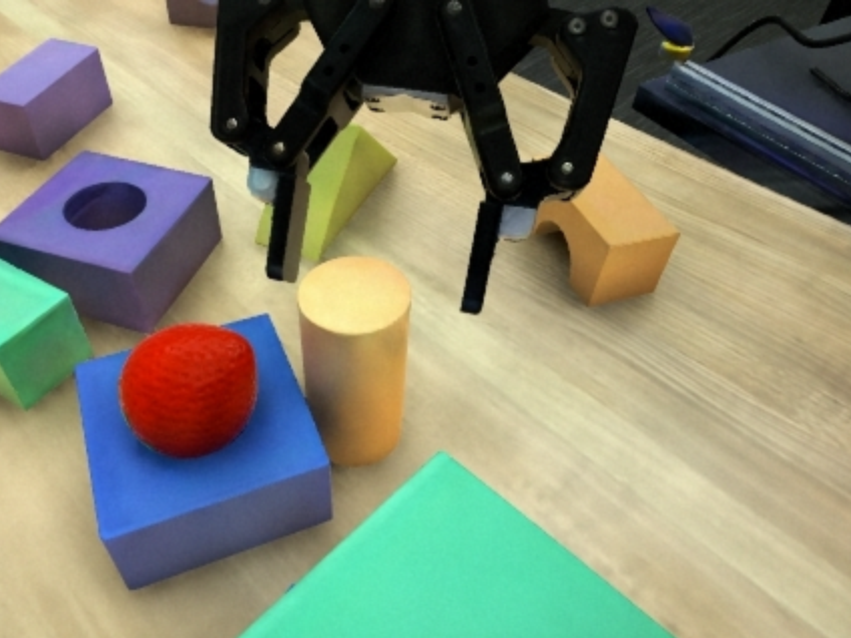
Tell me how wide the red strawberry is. 0.04 m
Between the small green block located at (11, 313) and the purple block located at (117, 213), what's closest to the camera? The small green block
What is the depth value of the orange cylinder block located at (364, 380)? 0.23 m
